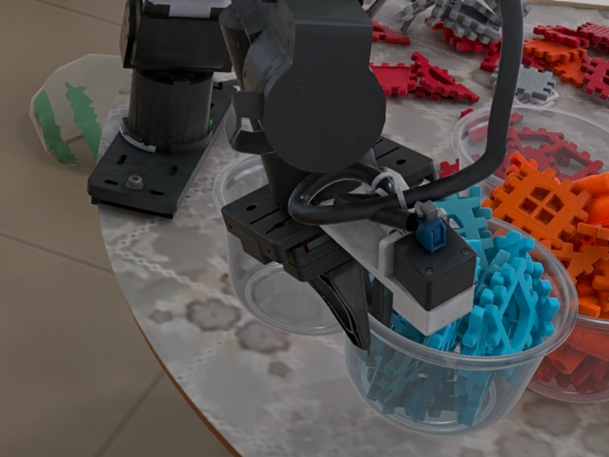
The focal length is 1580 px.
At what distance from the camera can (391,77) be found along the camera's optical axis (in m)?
1.39

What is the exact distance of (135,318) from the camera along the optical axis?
1.09 metres

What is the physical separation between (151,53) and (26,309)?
4.045 ft

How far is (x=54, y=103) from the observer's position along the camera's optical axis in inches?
103.86

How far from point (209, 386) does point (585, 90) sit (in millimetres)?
561

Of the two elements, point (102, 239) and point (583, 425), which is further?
point (102, 239)

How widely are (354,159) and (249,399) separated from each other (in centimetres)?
32.1

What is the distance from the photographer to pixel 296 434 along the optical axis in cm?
98.1

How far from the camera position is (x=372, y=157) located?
818mm

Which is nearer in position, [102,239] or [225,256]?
[225,256]

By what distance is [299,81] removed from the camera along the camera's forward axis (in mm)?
699

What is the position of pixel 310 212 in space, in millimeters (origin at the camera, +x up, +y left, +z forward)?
(8, -3, 767)

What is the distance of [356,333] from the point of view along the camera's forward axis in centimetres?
87.1

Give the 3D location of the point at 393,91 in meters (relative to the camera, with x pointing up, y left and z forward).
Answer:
(0.119, -0.077, 1.377)

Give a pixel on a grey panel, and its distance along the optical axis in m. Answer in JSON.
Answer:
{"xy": [533, 87], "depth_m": 1.407}

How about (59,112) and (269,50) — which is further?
(59,112)

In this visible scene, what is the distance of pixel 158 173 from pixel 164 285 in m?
0.12

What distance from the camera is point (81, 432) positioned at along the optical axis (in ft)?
6.91

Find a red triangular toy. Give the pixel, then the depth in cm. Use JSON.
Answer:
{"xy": [452, 87], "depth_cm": 138.5}
